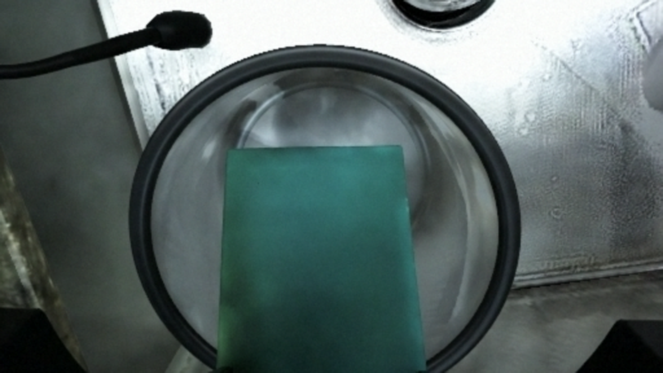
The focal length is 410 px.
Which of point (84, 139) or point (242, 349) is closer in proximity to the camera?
point (242, 349)

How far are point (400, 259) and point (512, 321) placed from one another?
22.7 cm

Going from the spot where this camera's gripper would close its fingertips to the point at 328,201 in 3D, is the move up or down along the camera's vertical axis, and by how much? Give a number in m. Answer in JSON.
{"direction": "up", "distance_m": 0.064}

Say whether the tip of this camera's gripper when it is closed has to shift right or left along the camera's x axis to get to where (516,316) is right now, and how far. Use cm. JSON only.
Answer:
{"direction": "right", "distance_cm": 15.3}

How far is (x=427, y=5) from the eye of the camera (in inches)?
11.03

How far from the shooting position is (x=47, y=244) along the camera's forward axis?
0.738ft

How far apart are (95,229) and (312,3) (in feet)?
0.726

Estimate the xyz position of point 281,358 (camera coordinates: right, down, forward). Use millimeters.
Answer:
(-17, 59, 141)

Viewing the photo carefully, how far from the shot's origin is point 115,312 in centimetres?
27.3

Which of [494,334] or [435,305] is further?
[494,334]

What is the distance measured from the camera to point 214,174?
1.042 feet

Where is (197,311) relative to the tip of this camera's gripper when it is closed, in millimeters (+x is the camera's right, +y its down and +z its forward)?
(-75, 3, 89)

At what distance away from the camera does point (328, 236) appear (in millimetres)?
154

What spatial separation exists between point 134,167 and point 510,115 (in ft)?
0.990

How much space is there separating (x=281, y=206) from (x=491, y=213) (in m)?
0.116

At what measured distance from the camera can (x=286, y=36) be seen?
1.032 feet

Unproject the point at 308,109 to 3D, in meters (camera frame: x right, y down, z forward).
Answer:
(-0.018, -0.060, 0.320)

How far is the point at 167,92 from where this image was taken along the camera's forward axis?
1.062ft

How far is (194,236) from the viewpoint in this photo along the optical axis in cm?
27.1

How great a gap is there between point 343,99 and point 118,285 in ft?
0.687

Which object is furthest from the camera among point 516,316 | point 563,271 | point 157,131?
point 563,271

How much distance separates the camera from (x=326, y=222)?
0.155 m

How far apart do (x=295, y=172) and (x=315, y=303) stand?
50 millimetres

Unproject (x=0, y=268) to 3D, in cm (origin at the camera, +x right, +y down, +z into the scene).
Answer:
(-16.3, 4.0, 20.1)

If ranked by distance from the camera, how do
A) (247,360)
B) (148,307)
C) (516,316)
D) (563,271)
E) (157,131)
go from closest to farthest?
1. (247,360)
2. (157,131)
3. (148,307)
4. (516,316)
5. (563,271)

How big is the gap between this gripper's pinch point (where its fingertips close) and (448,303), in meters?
0.123

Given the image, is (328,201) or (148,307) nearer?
(328,201)
